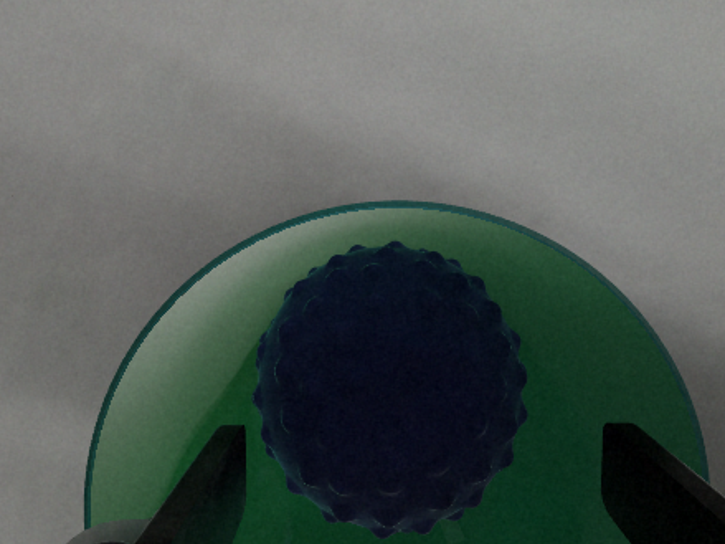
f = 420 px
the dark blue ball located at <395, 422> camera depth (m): 0.10
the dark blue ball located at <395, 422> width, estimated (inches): 3
